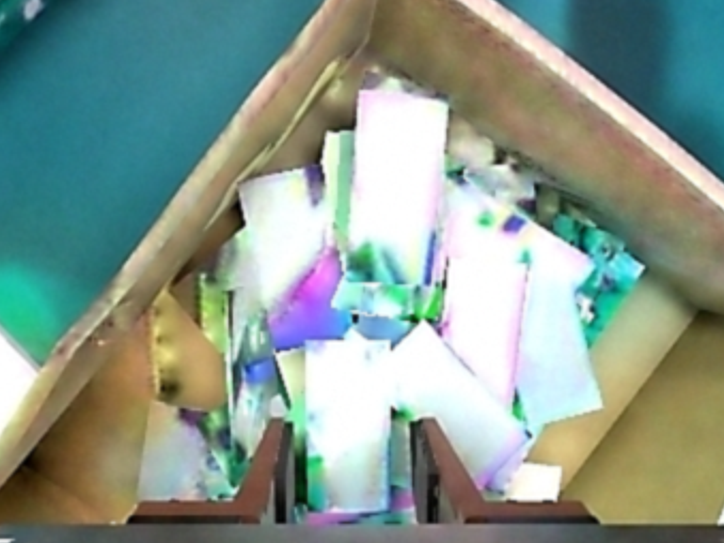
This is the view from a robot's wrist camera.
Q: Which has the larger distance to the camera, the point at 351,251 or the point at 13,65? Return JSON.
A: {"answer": "point at 13,65"}
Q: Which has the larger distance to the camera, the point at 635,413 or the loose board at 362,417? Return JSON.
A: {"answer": "point at 635,413"}
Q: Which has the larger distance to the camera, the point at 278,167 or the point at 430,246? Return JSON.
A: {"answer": "point at 278,167"}
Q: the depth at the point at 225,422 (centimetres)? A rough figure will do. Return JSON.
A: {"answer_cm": 23}
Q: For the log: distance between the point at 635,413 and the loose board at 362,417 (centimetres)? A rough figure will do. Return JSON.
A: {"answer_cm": 11}
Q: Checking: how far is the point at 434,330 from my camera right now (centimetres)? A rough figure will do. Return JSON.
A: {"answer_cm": 22}
